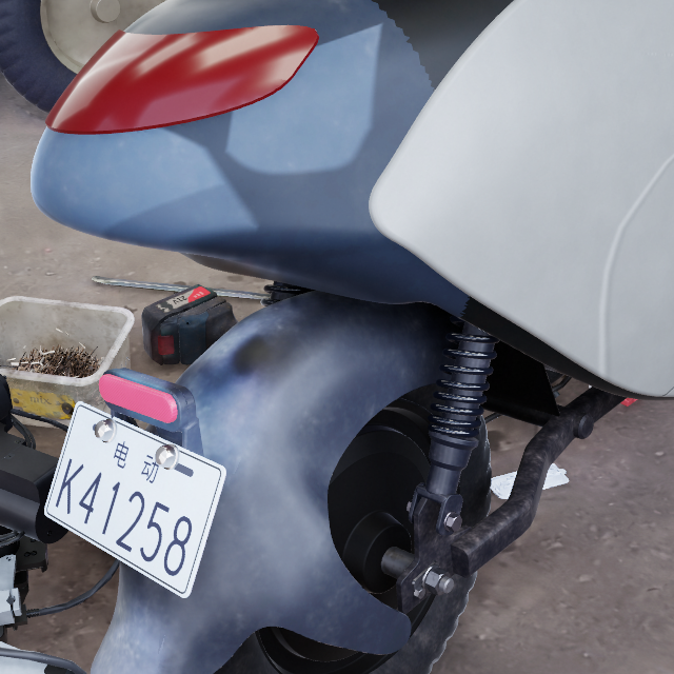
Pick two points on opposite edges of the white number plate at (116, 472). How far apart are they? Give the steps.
Actual size ≈ 9.2 cm
Edge pixels: (108, 552), (160, 438)
Size in pixels = √((160 - 108)² + (552 - 438)²) = 125 px
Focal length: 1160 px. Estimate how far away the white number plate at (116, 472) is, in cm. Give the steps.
Depth = focal length × actual size / size in pixels = 1160 × 9.2 / 125 = 85.4 cm
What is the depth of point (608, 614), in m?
1.19
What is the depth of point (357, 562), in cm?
94.5
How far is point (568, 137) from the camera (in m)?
0.84
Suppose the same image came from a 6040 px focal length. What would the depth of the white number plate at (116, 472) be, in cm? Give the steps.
Depth = focal length × actual size / size in pixels = 6040 × 9.2 / 125 = 444.5 cm
